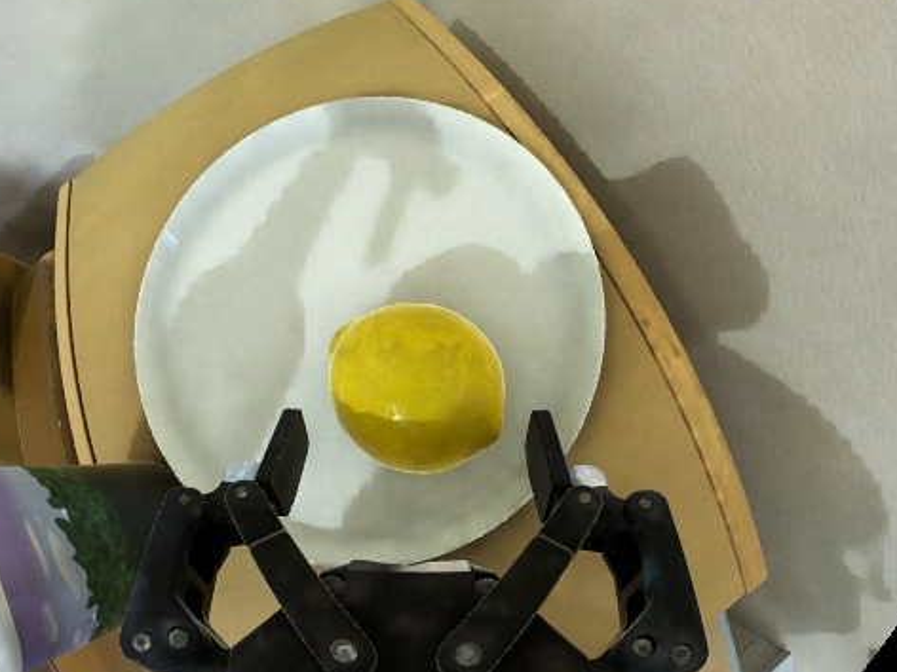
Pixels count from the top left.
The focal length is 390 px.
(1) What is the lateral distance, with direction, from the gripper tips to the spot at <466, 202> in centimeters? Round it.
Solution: right by 3 cm
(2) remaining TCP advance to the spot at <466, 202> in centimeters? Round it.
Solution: 9 cm
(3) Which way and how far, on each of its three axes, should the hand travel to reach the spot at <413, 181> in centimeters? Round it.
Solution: left by 0 cm, up by 7 cm, forward by 11 cm
